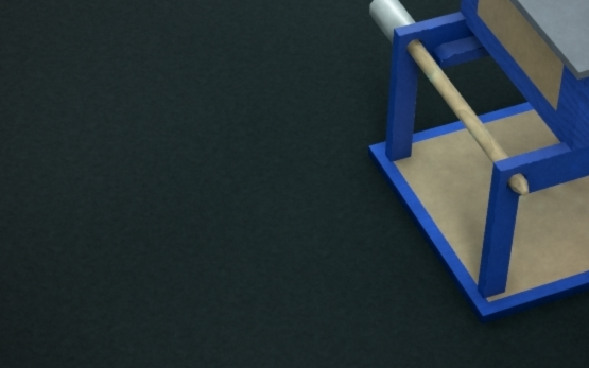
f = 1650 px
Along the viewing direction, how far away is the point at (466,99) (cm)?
about 104.7 centimetres
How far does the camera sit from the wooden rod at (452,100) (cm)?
about 89.8 centimetres
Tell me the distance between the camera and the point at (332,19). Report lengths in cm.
about 110.4 centimetres
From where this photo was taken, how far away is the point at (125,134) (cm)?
about 101.8 centimetres
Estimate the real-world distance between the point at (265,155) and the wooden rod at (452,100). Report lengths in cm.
about 15.2 centimetres
